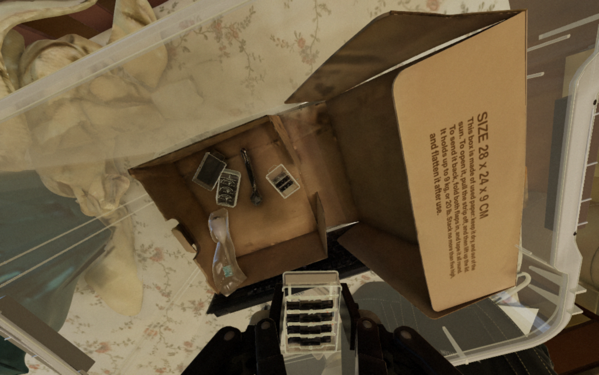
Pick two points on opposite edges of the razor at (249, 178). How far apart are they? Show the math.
Physical size ≈ 12.6 cm
Edge pixels: (240, 149), (258, 204)
Apparent size = √((258 − 240)² + (204 − 149)²) = 58 px
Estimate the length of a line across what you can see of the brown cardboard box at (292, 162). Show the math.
Physical size ≈ 48.3 cm
Edge pixels: (145, 162), (525, 163)
Apparent size = √((525 − 145)² + (163 − 162)²) = 380 px
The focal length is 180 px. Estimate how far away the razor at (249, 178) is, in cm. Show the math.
Distance = focal length × physical size ÷ apparent size = 180 × 12.6 ÷ 58 = 39.1 cm
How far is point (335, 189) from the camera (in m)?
0.394
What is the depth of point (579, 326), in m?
1.035
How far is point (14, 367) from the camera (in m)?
0.217
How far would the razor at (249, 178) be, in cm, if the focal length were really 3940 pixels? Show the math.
Distance = focal length × physical size ÷ apparent size = 3940 × 12.6 ÷ 58 = 855.9 cm
